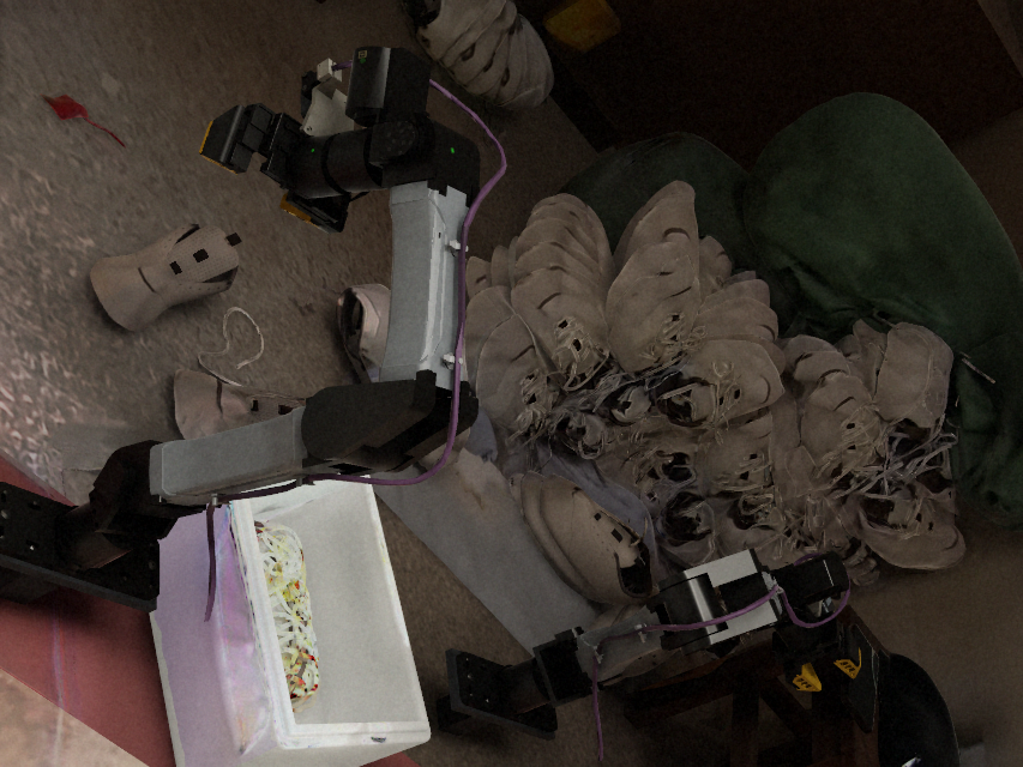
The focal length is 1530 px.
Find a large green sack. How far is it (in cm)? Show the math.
Pixel: (902, 216)
Endpoints: (797, 307), (973, 182)
Span in the image = √((973 - 797)² + (307 - 182)²) = 216 px
True span ≈ 36.3 cm
Depth = focal length · true span / span in the image = 1530 · 36.3 / 216 = 257.1 cm
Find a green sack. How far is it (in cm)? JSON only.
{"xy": [1020, 439], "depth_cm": 237.2}
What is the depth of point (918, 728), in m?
2.241
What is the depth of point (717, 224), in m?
2.668
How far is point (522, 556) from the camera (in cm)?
239.4
